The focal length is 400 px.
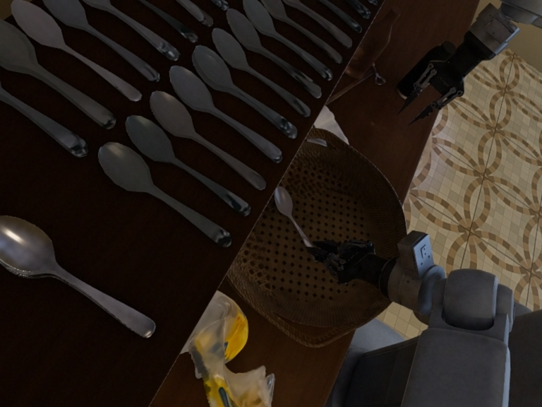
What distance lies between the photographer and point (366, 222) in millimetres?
1000

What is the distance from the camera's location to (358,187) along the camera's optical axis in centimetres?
101.8

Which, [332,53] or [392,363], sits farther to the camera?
[392,363]

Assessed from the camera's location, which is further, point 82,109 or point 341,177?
point 341,177

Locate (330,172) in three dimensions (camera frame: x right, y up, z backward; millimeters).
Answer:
(150, 79, -1020)

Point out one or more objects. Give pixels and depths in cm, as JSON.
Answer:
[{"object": "silver spoon", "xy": [283, 208], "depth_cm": 93.7}]

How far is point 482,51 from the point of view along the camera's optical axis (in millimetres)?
734

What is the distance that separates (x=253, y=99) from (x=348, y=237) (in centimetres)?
48.3

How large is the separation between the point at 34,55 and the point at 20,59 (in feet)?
0.054

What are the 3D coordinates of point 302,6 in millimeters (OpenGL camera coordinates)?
(56, 354, -726)

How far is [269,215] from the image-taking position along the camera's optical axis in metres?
0.920

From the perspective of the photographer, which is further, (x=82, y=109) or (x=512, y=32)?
(x=512, y=32)

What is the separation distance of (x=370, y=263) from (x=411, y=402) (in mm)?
250

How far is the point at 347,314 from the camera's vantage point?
0.851 m

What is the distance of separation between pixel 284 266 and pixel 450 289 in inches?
16.21

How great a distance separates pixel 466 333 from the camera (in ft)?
1.567

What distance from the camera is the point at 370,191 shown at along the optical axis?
101.0cm

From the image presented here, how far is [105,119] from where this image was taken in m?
0.513
